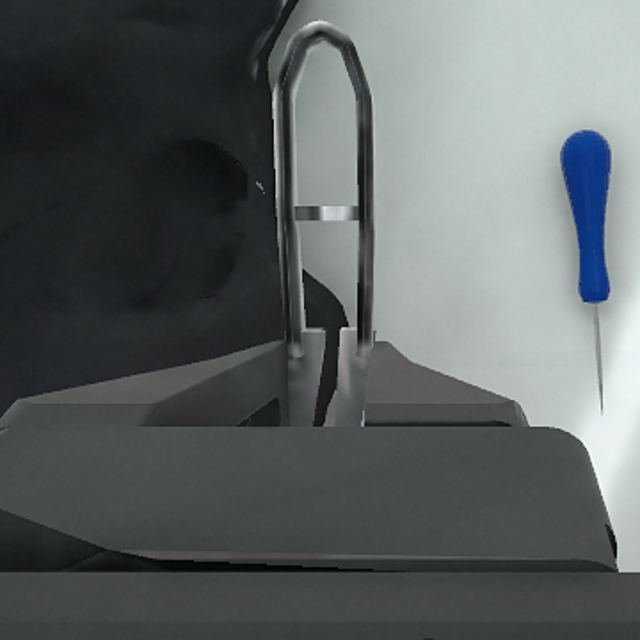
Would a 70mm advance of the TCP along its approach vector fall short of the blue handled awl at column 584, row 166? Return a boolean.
True
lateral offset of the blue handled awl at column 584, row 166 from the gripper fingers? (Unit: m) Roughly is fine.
0.08 to the right
